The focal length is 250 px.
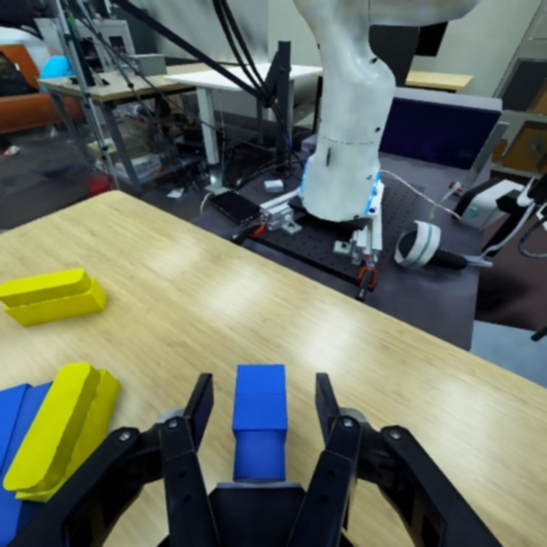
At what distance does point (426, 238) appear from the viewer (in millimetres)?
432

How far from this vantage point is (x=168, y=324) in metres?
0.337

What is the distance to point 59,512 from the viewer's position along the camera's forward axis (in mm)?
77

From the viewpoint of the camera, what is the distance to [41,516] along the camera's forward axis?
2.98 inches

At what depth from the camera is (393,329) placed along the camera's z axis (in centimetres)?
33.5

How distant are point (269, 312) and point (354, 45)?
385 mm

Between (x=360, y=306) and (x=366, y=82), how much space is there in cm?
31.7

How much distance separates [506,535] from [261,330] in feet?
0.903

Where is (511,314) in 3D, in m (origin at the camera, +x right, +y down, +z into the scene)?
(1.223, 0.212, 1.289)

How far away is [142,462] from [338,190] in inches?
18.27

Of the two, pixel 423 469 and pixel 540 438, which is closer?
pixel 423 469

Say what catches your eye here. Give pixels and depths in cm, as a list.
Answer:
- phone (225, 200): 65.2 cm
- hand controller (417, 245): 43.6 cm
- yellow block (81, 296): 32.4 cm
- blue building block (274, 385): 15.6 cm

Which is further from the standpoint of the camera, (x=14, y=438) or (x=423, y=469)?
(x=14, y=438)

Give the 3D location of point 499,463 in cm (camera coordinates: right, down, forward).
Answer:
(21.0, 17.6, 23.2)

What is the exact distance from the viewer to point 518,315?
1284mm

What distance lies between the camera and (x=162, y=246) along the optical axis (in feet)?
1.498

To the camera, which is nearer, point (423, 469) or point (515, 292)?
point (423, 469)

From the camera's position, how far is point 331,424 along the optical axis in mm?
120
